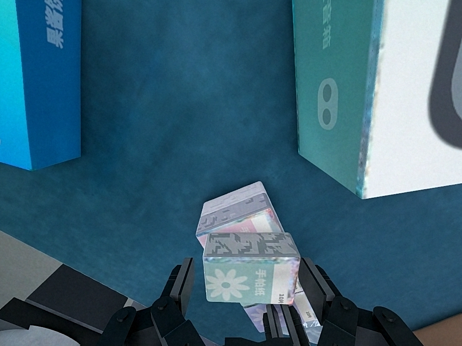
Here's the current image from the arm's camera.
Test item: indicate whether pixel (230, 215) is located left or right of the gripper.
left

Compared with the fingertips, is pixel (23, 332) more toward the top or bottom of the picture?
bottom

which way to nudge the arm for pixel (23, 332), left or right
left

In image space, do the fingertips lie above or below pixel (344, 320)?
above

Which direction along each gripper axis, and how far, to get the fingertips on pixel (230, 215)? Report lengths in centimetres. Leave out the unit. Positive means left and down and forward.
(+1.3, -3.8, +1.1)

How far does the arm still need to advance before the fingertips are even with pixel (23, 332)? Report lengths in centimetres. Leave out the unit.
7.6

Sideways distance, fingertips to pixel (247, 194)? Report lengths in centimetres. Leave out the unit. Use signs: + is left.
-0.4

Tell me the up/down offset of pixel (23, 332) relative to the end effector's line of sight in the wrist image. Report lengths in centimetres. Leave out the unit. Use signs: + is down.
+17.3

